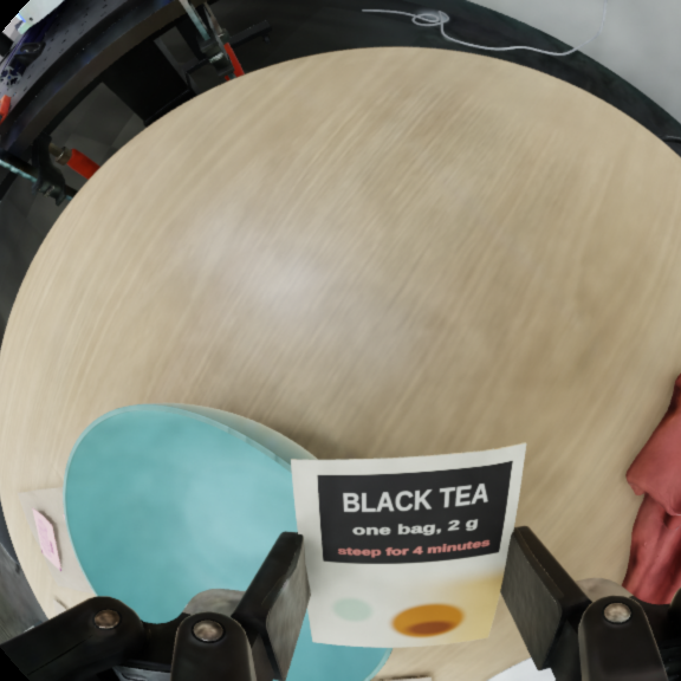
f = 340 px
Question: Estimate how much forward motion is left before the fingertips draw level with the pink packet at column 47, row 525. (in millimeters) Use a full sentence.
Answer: The fingertips would come level with the pink packet at column 47, row 525 after a forward move of 82 mm.

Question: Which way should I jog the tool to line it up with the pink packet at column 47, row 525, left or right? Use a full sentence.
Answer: The side of the gripper that the pink packet at column 47, row 525 is on is the left.

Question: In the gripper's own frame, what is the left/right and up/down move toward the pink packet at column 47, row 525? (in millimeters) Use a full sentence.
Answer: In the gripper's frame, pointing the fingers straight at the pink packet at column 47, row 525 calls for a shift of 309 mm left and 104 mm down.

